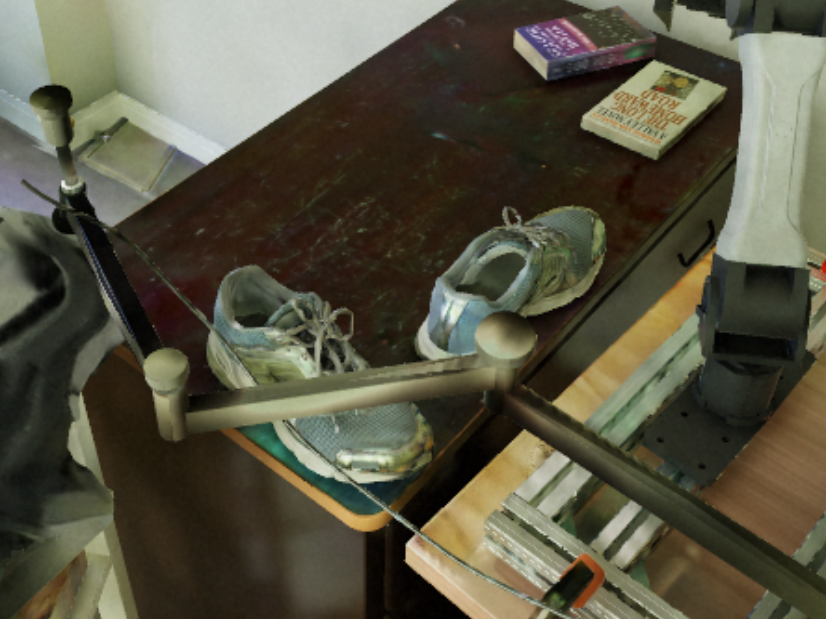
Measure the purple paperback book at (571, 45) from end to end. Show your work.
Actual size ≈ 18.0 cm
Edge pixels: (522, 56), (647, 28)
Size in pixels = √((647 - 522)² + (56 - 28)²) = 128 px
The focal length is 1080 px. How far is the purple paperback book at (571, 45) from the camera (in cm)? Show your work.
Depth = focal length × actual size / size in pixels = 1080 × 18.0 / 128 = 151.9 cm
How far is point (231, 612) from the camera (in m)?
1.322
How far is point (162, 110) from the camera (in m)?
2.663
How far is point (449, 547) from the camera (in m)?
0.937
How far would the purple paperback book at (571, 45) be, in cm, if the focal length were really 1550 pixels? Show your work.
Depth = focal length × actual size / size in pixels = 1550 × 18.0 / 128 = 218.0 cm
